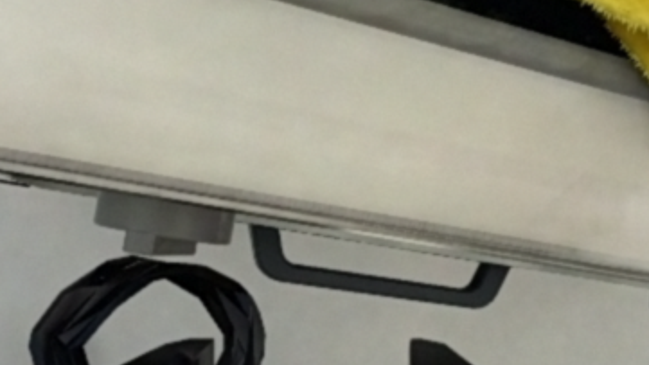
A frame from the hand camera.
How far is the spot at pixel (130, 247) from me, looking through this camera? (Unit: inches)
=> ~7 inches
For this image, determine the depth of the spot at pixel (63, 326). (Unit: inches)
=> ~3 inches
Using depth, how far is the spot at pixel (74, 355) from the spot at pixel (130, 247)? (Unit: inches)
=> ~4 inches
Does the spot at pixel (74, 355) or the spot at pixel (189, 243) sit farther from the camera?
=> the spot at pixel (189, 243)
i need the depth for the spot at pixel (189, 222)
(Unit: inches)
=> ~7 inches
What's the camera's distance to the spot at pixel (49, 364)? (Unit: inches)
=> ~3 inches
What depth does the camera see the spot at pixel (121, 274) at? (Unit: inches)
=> ~3 inches
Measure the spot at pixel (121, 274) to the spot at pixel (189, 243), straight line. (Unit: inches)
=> ~5 inches
